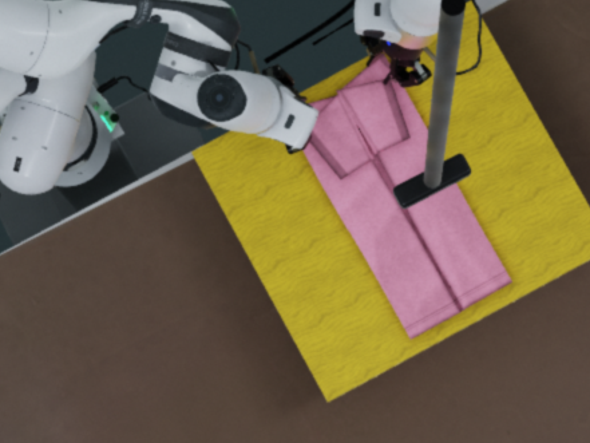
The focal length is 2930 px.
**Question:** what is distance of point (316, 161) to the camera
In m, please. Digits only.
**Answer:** 4.51

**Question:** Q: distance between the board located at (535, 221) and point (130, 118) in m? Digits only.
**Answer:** 1.13

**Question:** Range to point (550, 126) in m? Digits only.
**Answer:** 4.62

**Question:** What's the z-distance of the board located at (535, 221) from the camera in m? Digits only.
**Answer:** 4.50

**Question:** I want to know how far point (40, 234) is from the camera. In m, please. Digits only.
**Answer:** 4.62

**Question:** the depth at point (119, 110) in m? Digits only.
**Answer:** 5.39

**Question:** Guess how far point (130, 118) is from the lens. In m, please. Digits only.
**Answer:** 5.38

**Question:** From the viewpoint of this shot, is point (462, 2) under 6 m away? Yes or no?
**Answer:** yes

